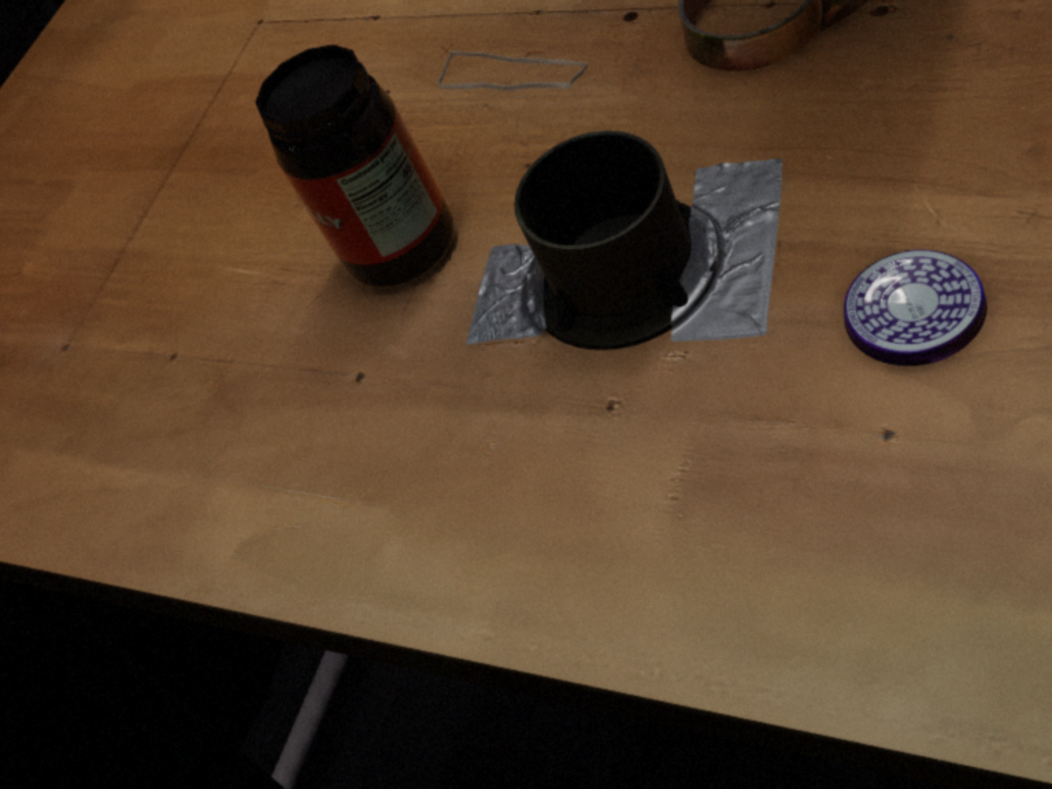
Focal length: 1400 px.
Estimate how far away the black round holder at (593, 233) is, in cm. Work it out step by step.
Real span ≈ 11.5 cm
Opposite edges: (582, 134), (637, 344)
Apparent span = √((637 - 582)² + (344 - 134)²) = 217 px
Depth = focal length · real span / apparent span = 1400 · 11.5 / 217 = 74.2 cm
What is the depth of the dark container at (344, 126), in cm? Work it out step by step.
Real span ≈ 14.0 cm
Opposite edges: (293, 56), (415, 279)
Apparent span = √((415 - 293)² + (279 - 56)²) = 254 px
Depth = focal length · real span / apparent span = 1400 · 14.0 / 254 = 77.2 cm
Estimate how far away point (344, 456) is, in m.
0.747
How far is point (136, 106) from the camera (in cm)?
102.0
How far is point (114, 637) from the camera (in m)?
1.303
